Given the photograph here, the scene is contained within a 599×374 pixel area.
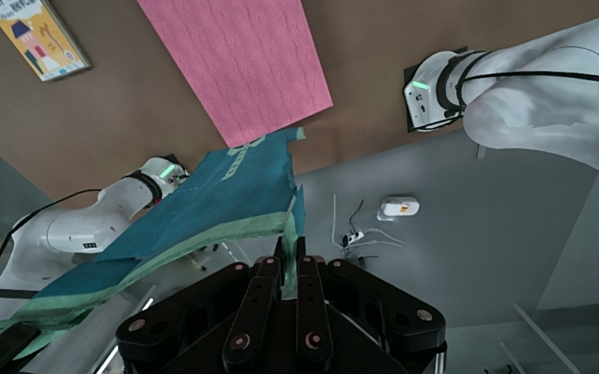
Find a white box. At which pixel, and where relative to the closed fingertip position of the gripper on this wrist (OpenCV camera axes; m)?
(390, 206), offset (0.780, 0.110, 1.421)

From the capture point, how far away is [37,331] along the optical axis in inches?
5.93

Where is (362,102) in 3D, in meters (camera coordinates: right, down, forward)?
(0.211, -0.284, 0.624)

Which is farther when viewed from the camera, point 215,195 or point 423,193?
point 423,193

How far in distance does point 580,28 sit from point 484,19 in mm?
345

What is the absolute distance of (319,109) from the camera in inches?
21.67

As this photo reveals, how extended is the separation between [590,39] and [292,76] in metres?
0.496

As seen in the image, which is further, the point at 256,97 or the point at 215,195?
the point at 256,97

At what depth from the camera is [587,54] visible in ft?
0.787

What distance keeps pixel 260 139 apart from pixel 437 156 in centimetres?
148.0

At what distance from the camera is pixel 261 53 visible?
1.601ft

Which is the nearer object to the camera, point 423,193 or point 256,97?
point 256,97

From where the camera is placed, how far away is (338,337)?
0.068 m

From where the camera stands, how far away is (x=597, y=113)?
0.736ft

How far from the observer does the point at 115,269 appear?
221mm

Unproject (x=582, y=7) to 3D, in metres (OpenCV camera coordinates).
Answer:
(0.742, -0.472, 0.487)

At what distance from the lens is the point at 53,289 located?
0.189 m

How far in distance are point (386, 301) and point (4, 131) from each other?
1403 mm

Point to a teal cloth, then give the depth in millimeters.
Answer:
[256,206], 194 millimeters
